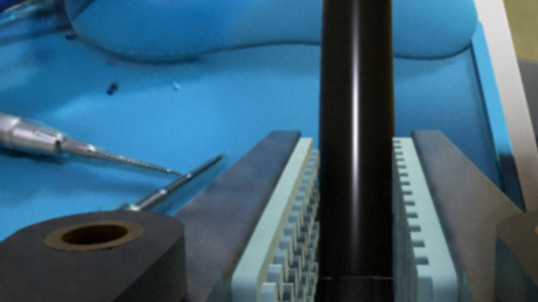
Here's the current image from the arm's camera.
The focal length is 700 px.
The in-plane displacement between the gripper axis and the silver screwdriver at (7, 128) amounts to 0.089 m to the left and 0.001 m up.
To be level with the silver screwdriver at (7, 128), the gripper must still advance 0.068 m.
